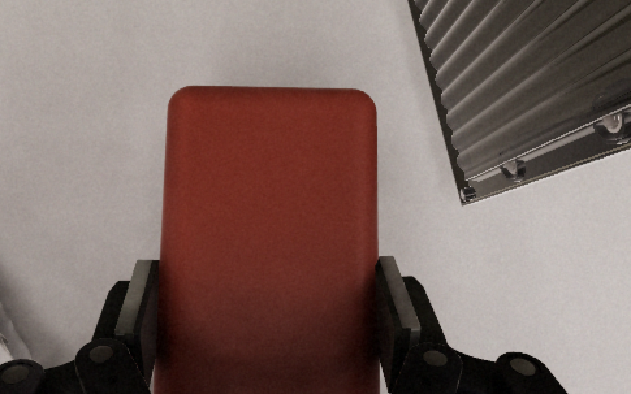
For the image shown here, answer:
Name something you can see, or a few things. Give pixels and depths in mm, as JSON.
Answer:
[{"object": "red block", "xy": [285, 281], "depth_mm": 174}]

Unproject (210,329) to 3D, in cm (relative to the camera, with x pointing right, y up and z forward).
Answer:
(-2.9, -3.7, 17.0)

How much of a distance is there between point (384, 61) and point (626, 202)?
0.174m

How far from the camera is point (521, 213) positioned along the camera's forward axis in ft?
1.283

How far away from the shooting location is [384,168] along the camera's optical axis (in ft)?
1.267

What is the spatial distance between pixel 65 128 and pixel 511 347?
303 millimetres

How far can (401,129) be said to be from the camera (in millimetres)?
391

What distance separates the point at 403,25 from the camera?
1.313 feet

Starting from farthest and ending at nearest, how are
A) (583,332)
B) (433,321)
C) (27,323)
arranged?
(583,332), (27,323), (433,321)

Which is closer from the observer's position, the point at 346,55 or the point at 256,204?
the point at 256,204

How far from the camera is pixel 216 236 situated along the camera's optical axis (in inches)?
6.85

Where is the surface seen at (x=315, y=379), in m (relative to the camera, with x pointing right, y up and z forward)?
(0.000, -0.050, 0.171)

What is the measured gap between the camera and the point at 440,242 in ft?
1.258

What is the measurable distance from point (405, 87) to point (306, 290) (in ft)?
0.814

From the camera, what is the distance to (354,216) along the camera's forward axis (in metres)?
0.178

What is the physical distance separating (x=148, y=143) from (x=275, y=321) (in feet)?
0.761

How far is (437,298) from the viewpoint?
379 mm

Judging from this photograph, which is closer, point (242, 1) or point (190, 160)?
point (190, 160)
